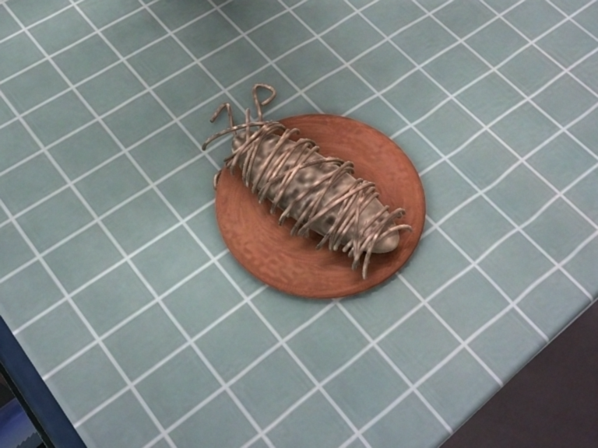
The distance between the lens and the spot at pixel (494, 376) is 18.5 in.
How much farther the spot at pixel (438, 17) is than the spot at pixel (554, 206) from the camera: 3.3 in.
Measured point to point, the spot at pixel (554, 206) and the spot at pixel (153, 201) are 11.7 in apart.
